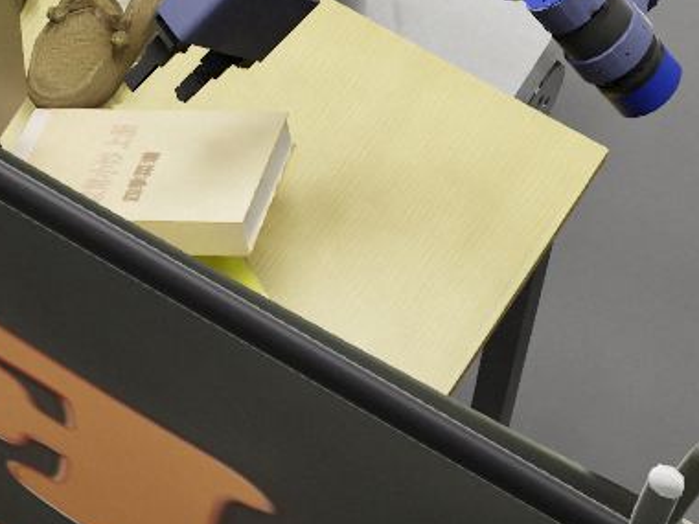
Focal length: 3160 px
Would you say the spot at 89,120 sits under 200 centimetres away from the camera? Nope.
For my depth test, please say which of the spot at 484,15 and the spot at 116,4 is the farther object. The spot at 484,15.
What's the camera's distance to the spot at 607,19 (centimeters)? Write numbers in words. Two hundred fifty-seven centimetres.
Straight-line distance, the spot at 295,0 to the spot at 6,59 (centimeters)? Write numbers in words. Twenty-eight centimetres.
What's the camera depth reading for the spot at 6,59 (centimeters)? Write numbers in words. Two hundred ninety-seven centimetres.
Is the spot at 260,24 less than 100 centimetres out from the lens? Nope.
